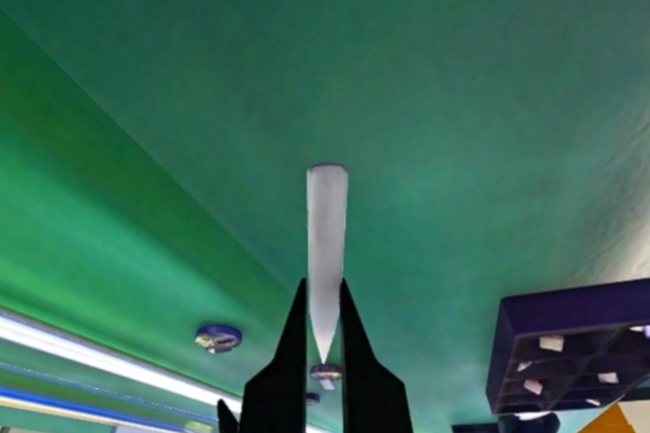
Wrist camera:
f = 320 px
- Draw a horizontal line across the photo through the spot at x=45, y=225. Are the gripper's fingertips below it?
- Yes.
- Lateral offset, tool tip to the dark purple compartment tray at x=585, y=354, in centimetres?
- That's 21.9 centimetres right.
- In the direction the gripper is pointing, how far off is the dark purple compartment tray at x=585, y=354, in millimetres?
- 67 millimetres ahead.
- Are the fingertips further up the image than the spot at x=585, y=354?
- Yes.
